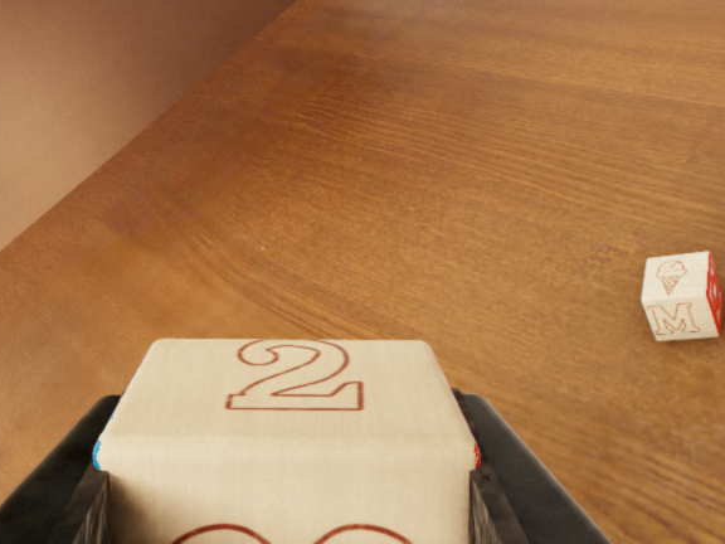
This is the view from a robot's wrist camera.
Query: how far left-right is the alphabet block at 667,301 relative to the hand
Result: That's 173mm right.
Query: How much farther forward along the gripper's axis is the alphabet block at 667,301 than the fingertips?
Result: Close to 283mm.
